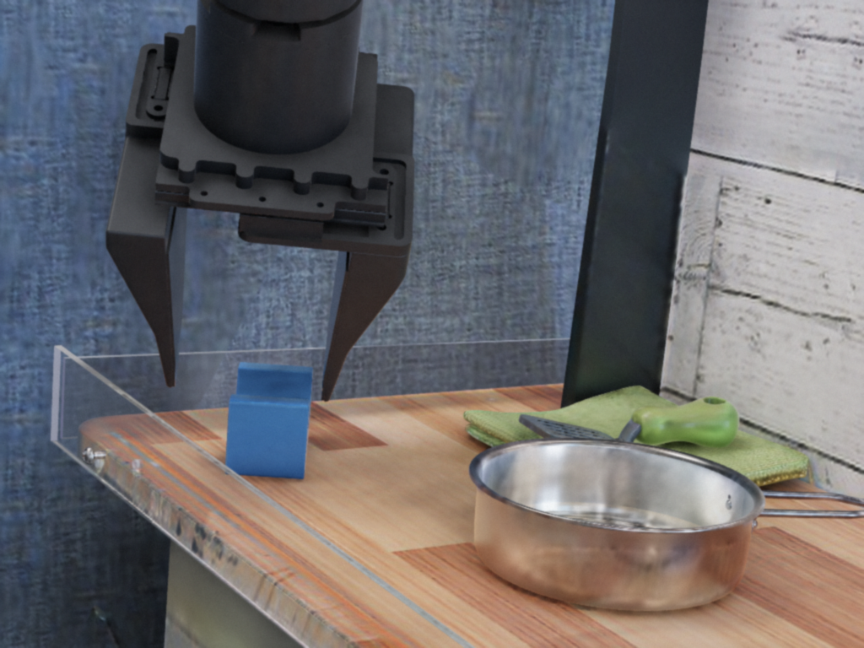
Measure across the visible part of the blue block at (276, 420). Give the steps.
Real size ≈ 3.0 cm
Opposite edges: (227, 417), (309, 423)
Size in the image = √((309 − 227)² + (423 − 417)²) = 82 px
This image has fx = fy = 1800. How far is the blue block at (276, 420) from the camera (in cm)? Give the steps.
Distance from the camera = focal length × real size ÷ size in the image = 1800 × 3.0 ÷ 82 = 65.9 cm
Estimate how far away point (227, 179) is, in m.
0.626
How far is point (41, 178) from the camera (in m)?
0.767
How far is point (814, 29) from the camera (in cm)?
71.2
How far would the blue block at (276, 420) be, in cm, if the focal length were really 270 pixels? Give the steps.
Distance from the camera = focal length × real size ÷ size in the image = 270 × 3.0 ÷ 82 = 9.9 cm
